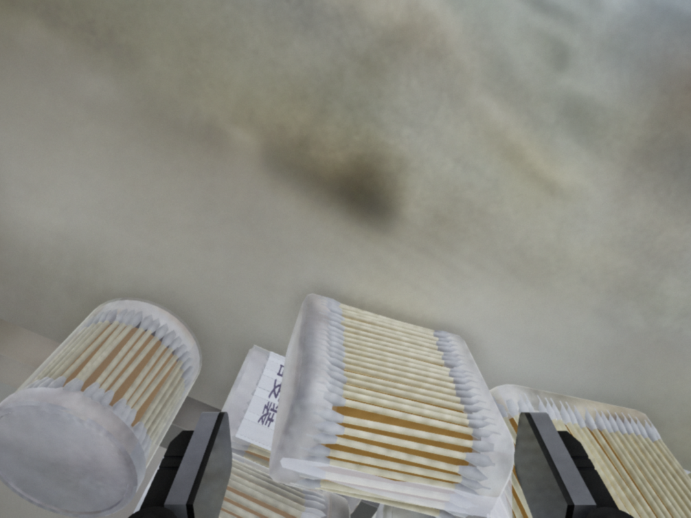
Operator: From this vantage point, how far off is the surface at (x=152, y=484)? Use cm. Just the number.
Robot: 13.8
Operator: From this vantage point, how far off is the swab pack near (x=428, y=396)? Use cm. Just the number.
Robot: 20.1
Operator: From this vantage point, how far off is the surface at (x=348, y=402)? Use cm. Just the number.
Robot: 17.9
Operator: From this vantage point, how far off is the surface at (x=631, y=484)? Use cm. Just the number.
Robot: 20.4
